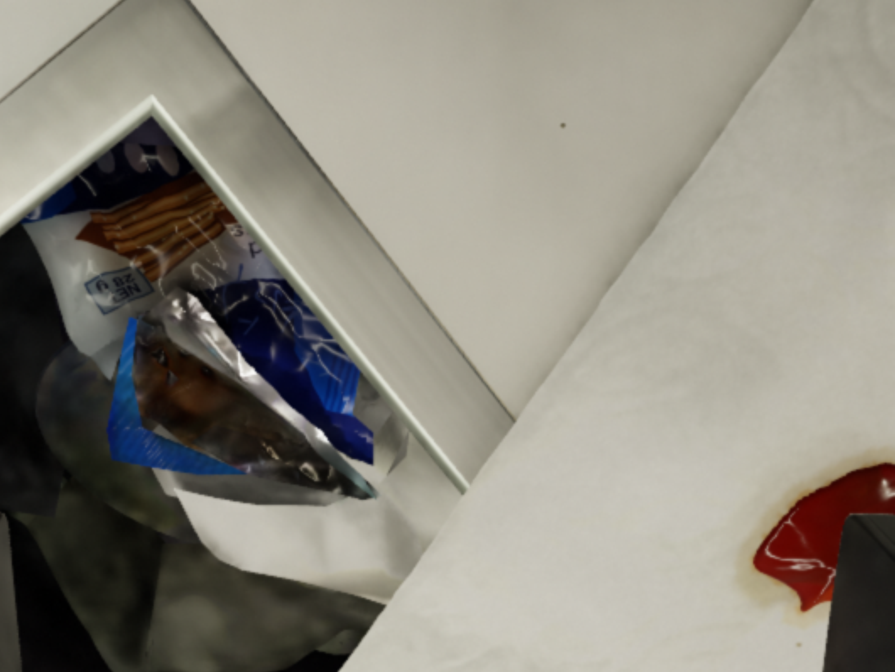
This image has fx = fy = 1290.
From this vantage point, how far off is the spot at (517,456)? -> 25.9 cm or so.
Give the two-axis move, ignoring depth, that centers the gripper on the spot at (640,623). -> 5.4 cm to the right and 6.9 cm down, then it's aligned.
Relative to where the hand is now, is the spot at (661,563) left or right? -> I'm going with right.
From the tips of the fingers, how far forward along the approach axis is the spot at (640,623)? -> Around 10.9 cm to go.
L/R offset to the spot at (517,456) from the tips? -> It comes to 2.6 cm to the right.
